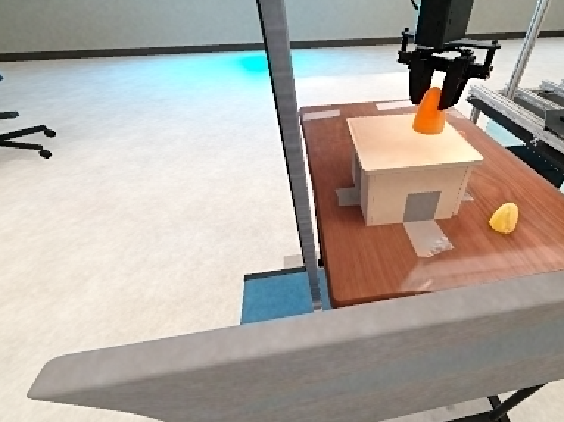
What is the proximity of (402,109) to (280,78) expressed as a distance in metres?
0.619

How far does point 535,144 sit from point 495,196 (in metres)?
0.274

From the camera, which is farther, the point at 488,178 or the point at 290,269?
the point at 290,269

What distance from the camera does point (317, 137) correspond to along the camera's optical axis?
1.888 ft

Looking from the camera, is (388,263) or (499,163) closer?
(388,263)

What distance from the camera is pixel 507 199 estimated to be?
0.345m

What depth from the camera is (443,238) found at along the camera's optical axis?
0.315 meters

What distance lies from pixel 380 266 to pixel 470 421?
70.1 centimetres

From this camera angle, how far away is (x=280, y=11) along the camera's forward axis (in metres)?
0.115

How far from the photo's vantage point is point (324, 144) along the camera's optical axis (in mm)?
547

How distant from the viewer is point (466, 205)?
1.156 ft

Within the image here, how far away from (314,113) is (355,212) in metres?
0.375

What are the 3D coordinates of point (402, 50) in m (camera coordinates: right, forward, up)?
(0.131, 0.271, 0.172)

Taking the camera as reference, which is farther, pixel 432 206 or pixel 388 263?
pixel 432 206

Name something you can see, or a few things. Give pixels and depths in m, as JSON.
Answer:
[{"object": "drawer box", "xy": [439, 169], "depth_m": 0.292}]

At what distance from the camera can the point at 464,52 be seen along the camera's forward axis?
0.722ft

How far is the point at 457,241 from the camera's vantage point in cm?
30.8

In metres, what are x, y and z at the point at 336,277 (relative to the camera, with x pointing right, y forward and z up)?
(0.067, 0.308, -0.076)
